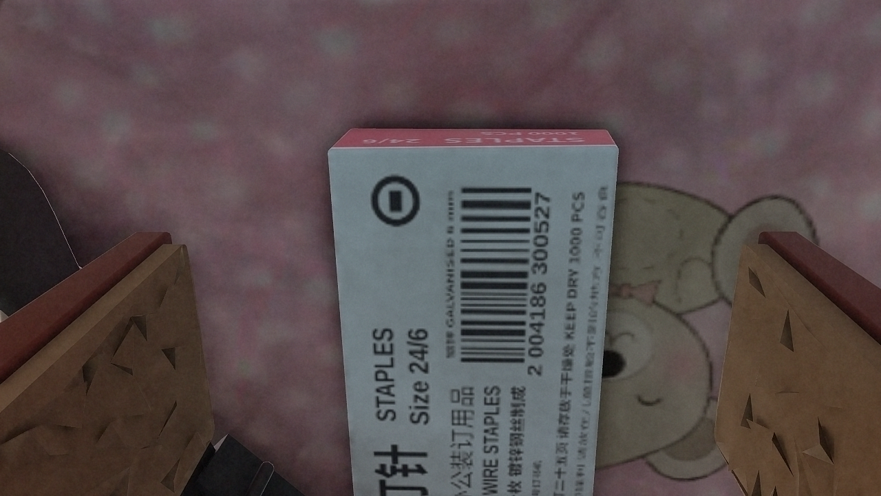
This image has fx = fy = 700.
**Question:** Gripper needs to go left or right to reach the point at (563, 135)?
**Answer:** right

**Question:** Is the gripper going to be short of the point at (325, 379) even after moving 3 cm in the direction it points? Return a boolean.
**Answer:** true

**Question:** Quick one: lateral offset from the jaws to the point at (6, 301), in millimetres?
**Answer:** left 57 mm

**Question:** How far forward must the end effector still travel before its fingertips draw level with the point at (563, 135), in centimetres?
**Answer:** 3.3 cm

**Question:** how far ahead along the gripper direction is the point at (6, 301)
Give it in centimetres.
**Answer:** 1.4 cm

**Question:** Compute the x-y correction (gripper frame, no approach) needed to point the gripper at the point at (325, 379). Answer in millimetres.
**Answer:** left 24 mm, down 30 mm

